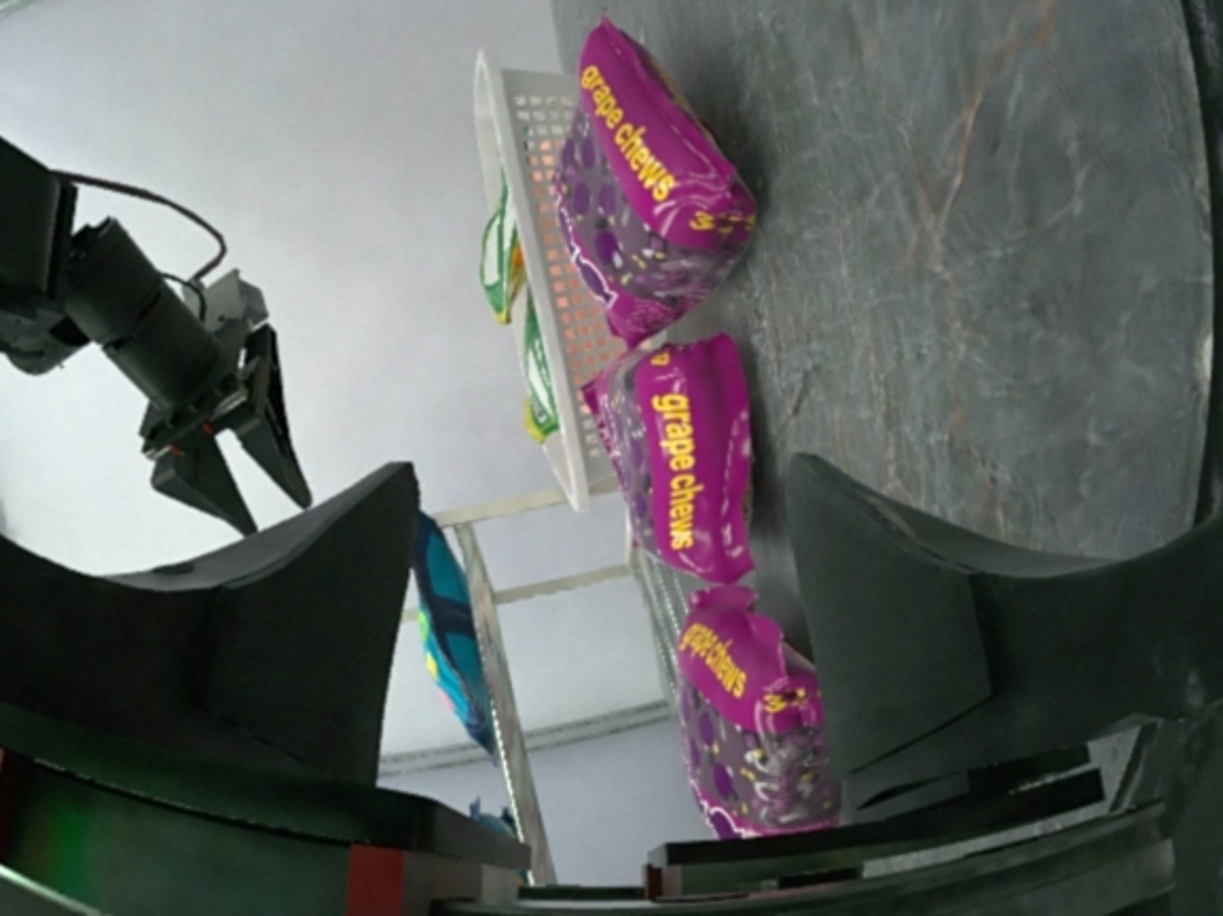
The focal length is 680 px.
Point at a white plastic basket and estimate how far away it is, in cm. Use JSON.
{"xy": [506, 83], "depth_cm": 44.0}
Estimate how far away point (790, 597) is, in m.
0.369
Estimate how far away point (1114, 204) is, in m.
0.117
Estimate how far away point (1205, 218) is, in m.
0.093
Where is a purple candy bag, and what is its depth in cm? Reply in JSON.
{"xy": [614, 208], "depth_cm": 32.8}
